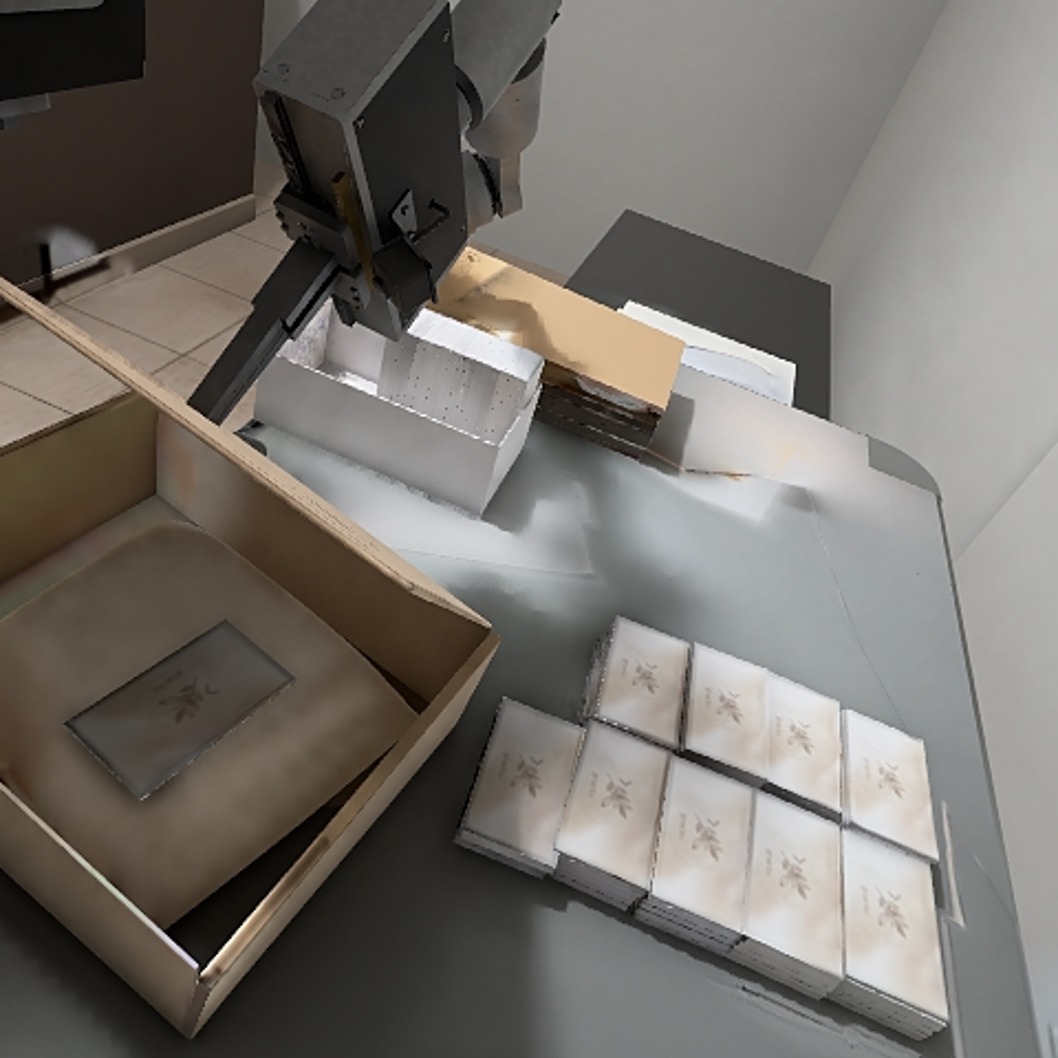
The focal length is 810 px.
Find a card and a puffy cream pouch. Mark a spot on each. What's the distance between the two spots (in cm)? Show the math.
Card: pixel (139, 713), depth: about 36.3 cm
Puffy cream pouch: pixel (338, 691), depth: about 40.9 cm
Offset across the image: about 8.1 cm
Depth offset = 40.9 - 36.3 = 4.6 cm
Total distance = sqrt(offset across the image^2 + depth offset^2) = sqrt(8.1^2 + 4.6^2) = 9.3 cm
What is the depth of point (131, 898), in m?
0.347
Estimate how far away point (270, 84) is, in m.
0.311
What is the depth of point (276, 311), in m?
0.363
